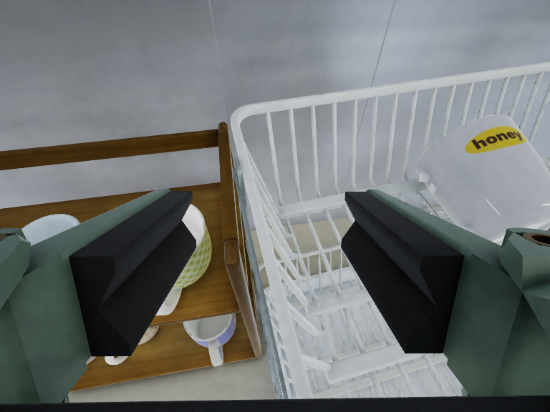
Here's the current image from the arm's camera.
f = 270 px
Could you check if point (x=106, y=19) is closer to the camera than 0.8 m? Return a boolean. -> true
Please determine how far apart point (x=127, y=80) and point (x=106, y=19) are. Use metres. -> 0.071
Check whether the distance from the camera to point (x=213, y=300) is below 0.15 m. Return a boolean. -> false
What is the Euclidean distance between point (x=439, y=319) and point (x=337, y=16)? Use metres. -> 0.404
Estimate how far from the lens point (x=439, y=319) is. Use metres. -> 0.051
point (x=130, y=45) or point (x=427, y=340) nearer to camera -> point (x=427, y=340)
